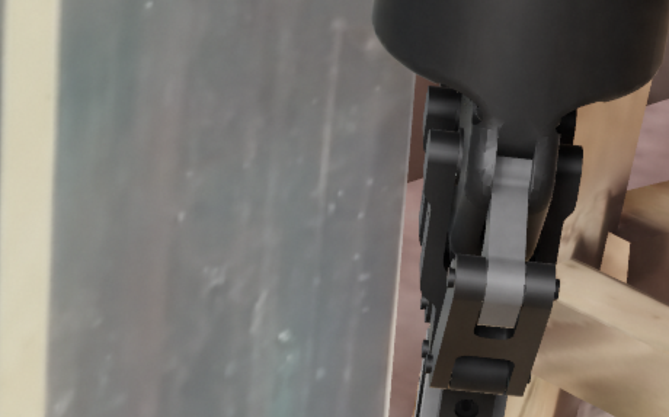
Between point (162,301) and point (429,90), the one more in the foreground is point (429,90).
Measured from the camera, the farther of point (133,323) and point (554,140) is point (133,323).
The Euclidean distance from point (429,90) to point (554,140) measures 5.7cm.
